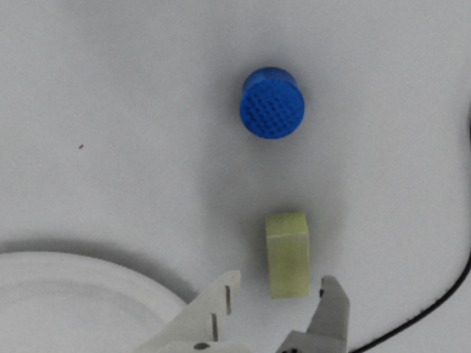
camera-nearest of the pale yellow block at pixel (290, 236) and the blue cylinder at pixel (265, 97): the blue cylinder
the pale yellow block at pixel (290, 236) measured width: 2.0 centimeters
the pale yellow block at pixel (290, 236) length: 4.3 centimeters
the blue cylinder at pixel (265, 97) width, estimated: 2.6 centimeters
